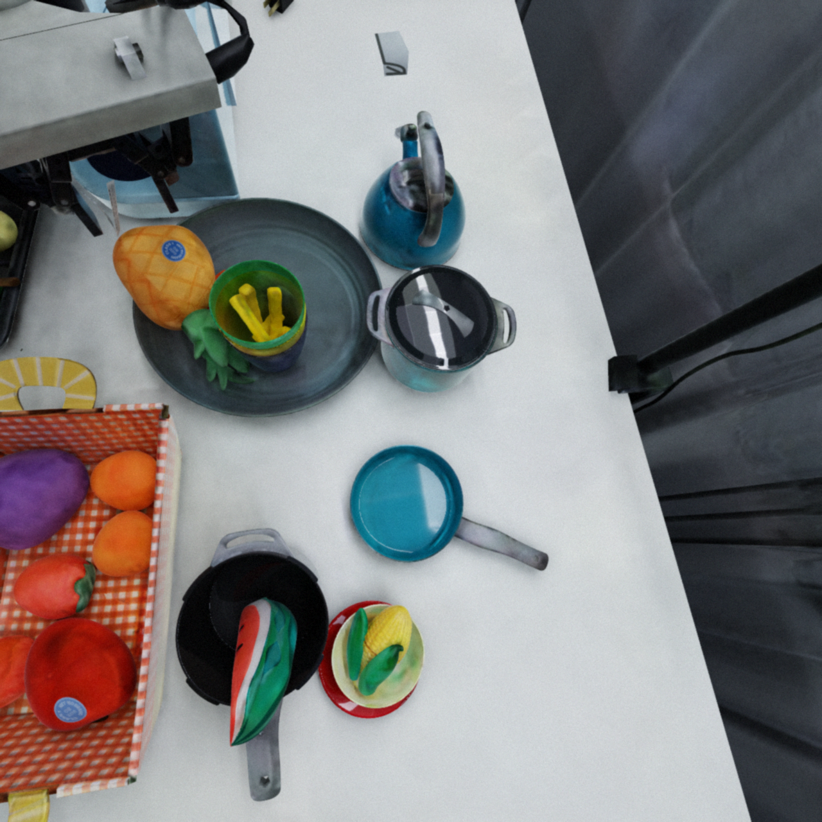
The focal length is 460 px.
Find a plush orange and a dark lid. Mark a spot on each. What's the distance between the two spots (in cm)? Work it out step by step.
Plush orange: at (115, 484), depth ≈ 39.6 cm
Dark lid: at (440, 306), depth ≈ 42.7 cm
Gap in the image plane ≈ 32.7 cm
Depth gap = 42.7 − 39.6 = 3.1 cm
Distance = √(gap in the image plane² + depth gap²) = √(32.7² + 3.1²) = 32.8 cm
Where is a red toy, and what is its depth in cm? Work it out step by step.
Pixel: (56, 681)
Edges: (62, 619), (93, 722)
Size in pixels = √((93 − 62)² + (722 − 619)²) = 108 px
True size ≈ 8.2 cm
Depth = focal length × true size / size in pixels = 460 × 8.2 / 108 = 34.9 cm
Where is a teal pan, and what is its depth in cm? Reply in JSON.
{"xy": [400, 495], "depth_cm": 47.7}
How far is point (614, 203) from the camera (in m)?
1.15
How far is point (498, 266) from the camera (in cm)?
56.9
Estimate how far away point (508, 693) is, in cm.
44.7
